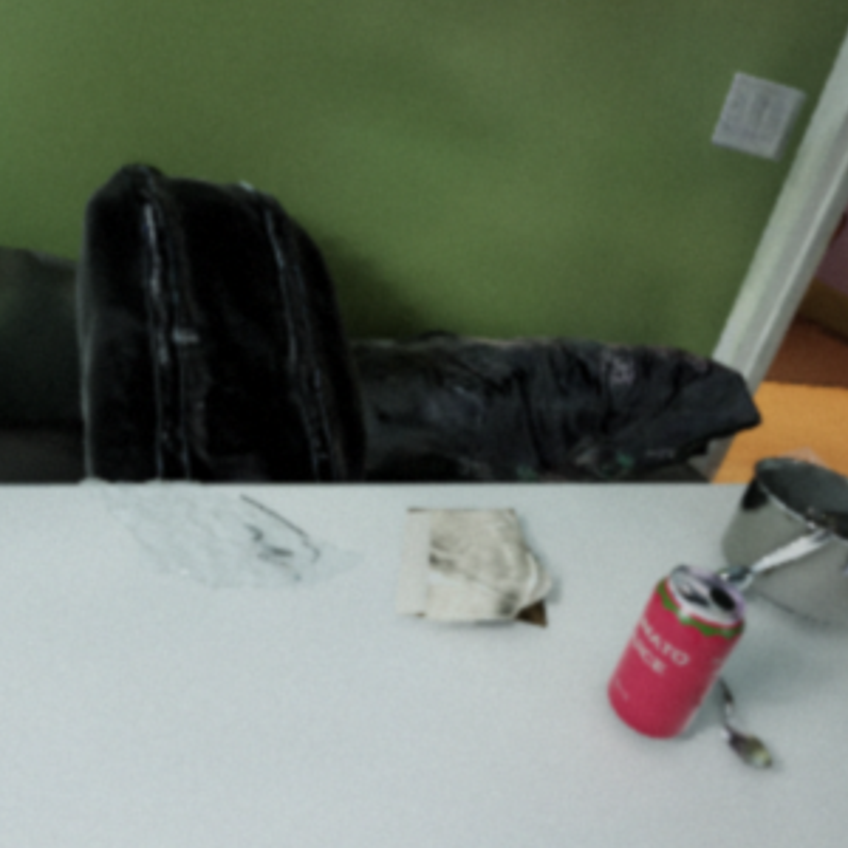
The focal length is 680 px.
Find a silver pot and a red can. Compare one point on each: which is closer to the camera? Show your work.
Silver pot: pixel (770, 498), depth ≈ 68.0 cm
Red can: pixel (708, 614), depth ≈ 45.2 cm
Comparison: 45.2 < 68.0
Closer to the camera: red can
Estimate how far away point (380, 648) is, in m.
0.521
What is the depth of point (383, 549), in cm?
62.5
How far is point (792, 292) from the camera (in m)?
1.460
